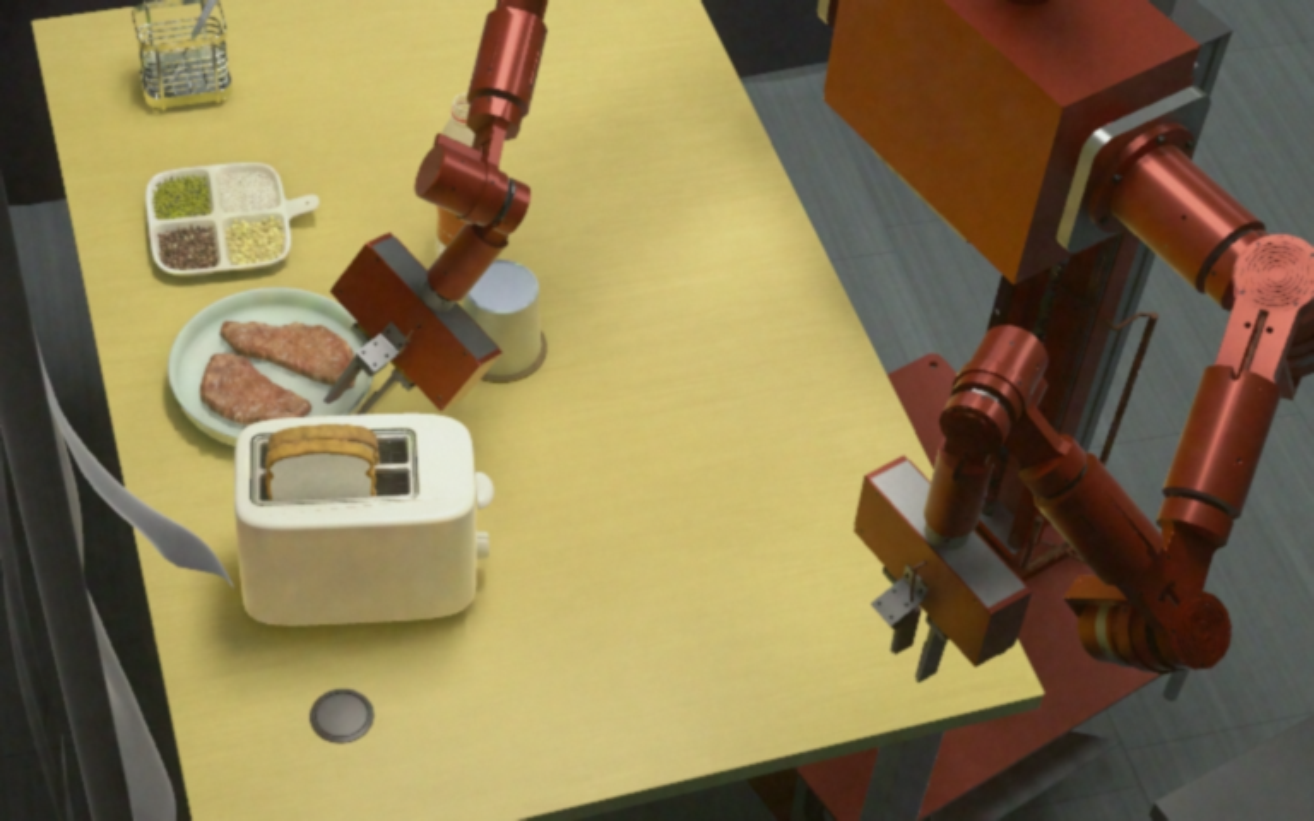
depth order the metal wire basket @ column 204, row 77 vs the white toaster - farther: The metal wire basket
the metal wire basket @ column 204, row 77 to the white divided tray @ column 166, row 224 straight line: 0.7 feet
physical length of the bread slice @ column 317, row 471: 0.3 feet
distant one of the bread slice @ column 317, row 471, the white divided tray: The white divided tray
